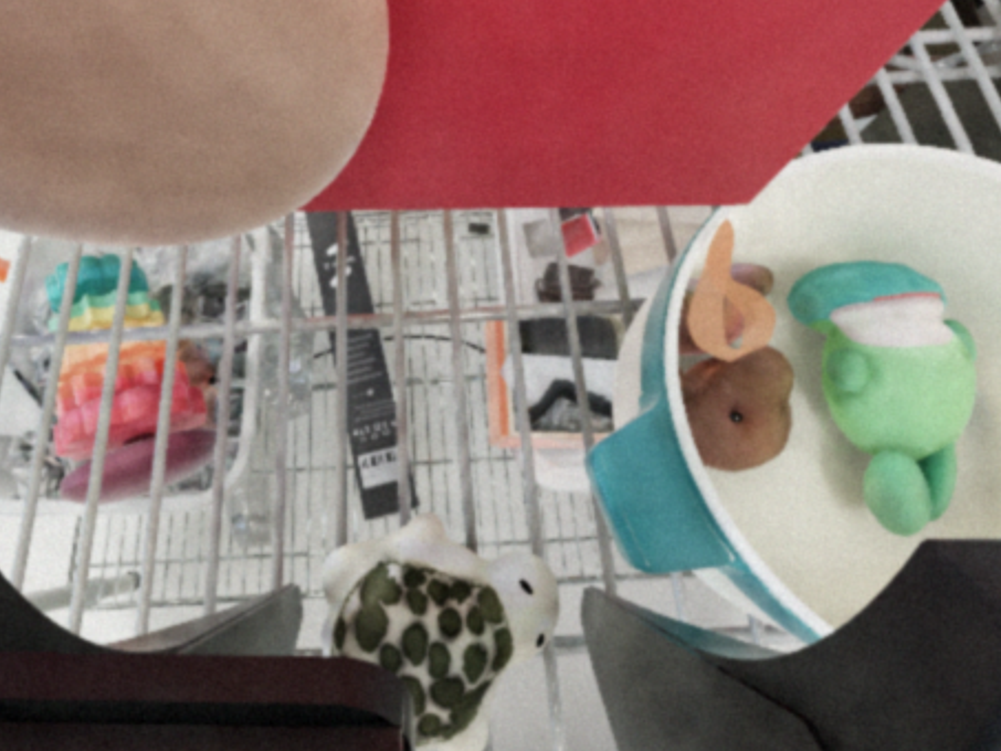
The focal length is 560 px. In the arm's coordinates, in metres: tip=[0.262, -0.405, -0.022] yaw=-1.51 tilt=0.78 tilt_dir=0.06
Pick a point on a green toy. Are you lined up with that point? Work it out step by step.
Green toy: at (878, 367)
Going straight down, the gripper lands at: (440, 589)
Gap right in the picture ≈ 0.121 m
Gap up in the picture ≈ 0.060 m
Picture right, in the arm's axes = (cos(yaw), sin(yaw)) = (cos(-1.51), sin(-1.51)) = (0.061, -0.998)
Picture up, in the arm's axes = (-sin(yaw), cos(yaw)) = (0.998, 0.061)
Move = gap right × picture right + gap up × picture up = 0.121 × (0.061, -0.998) + 0.060 × (0.998, 0.061) = (0.067, -0.117) m
New position = tip + move = (0.262, -0.405) + (0.067, -0.117) = (0.329, -0.522) m
Distance to move = √(0.067² + (-0.117)²) = 0.135 m
Lined up (within 0.02 m)? 0.135 ≥ 0.02, so no
